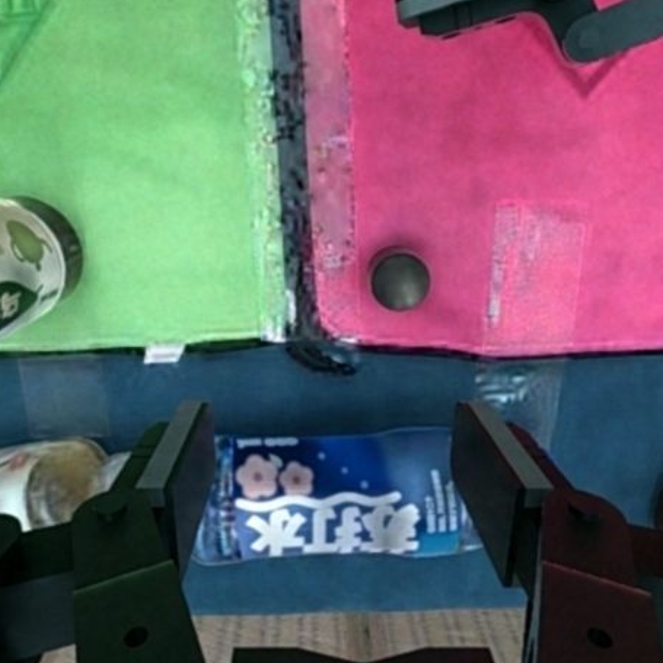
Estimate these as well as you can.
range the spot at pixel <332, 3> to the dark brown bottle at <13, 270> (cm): 19.6
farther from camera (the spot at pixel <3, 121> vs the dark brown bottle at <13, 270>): spot at pixel <3, 121>
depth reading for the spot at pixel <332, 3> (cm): 24.4
